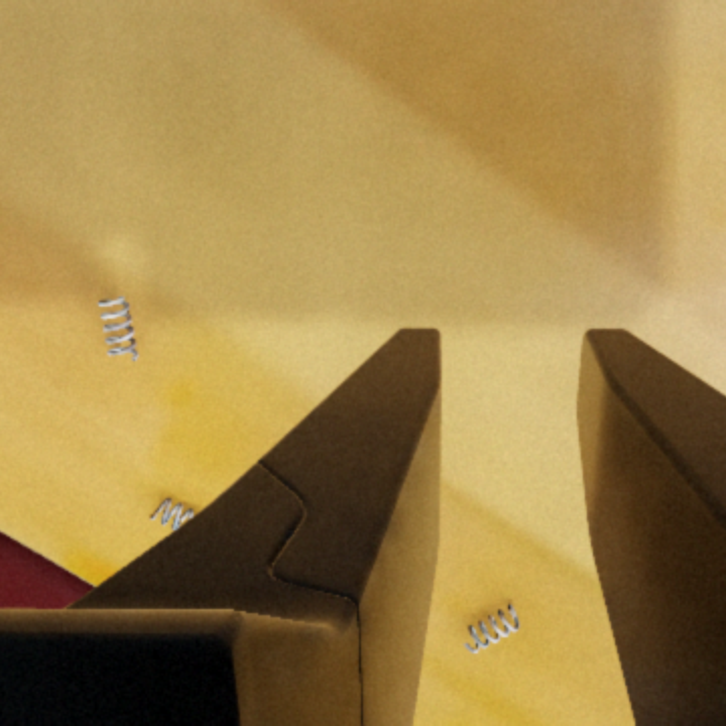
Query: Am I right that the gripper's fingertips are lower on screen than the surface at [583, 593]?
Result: No.
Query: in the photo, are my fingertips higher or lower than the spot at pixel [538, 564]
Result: In the photo, the fingertips appear higher than the spot at pixel [538, 564].
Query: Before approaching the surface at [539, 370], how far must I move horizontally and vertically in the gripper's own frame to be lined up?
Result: It's 0.4 in right and 1.3 in down.
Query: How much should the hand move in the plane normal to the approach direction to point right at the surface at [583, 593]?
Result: Shift 0.7 in right and 2.9 in down.
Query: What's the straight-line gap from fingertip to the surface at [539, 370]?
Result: 2.6 in from the fingertips.
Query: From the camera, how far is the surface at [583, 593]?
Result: 7.5 in or so.
